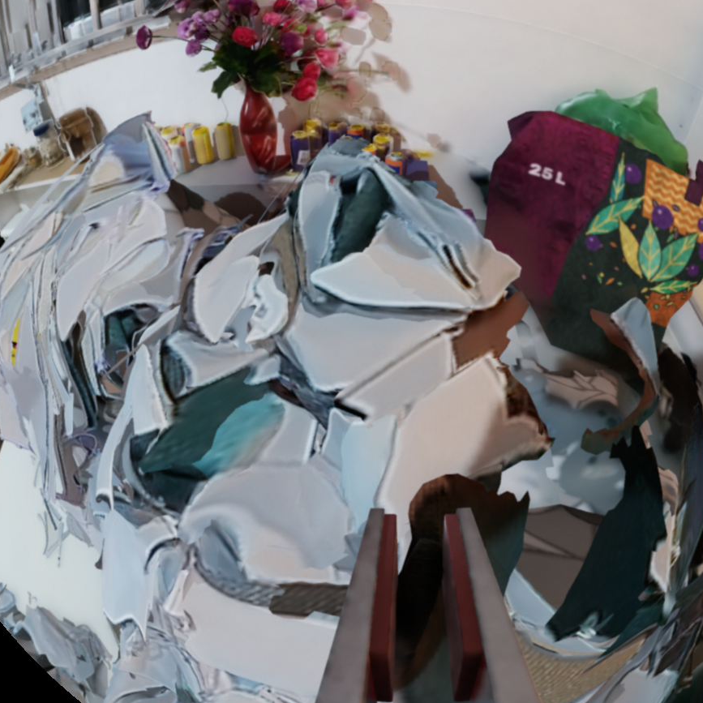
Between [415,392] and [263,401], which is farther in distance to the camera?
[263,401]

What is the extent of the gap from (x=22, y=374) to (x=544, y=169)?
72.8 cm

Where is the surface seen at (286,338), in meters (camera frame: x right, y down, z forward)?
(-0.040, -0.007, 0.223)

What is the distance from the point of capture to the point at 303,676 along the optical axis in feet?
0.52

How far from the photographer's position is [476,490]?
154 mm

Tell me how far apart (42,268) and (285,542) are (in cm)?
33.6

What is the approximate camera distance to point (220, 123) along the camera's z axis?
22.20 inches

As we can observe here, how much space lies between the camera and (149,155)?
314 mm

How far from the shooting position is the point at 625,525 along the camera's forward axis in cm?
15.2

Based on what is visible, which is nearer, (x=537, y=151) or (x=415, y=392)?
(x=415, y=392)

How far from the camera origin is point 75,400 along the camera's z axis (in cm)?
37.0

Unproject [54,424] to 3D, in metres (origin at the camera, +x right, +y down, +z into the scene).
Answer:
(-0.335, 0.096, 0.313)

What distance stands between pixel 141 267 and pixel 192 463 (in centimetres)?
21.4

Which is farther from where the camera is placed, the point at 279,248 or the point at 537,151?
the point at 537,151

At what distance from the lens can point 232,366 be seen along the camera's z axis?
0.763 feet

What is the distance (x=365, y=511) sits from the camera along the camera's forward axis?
0.19 meters

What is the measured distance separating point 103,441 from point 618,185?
73.8cm
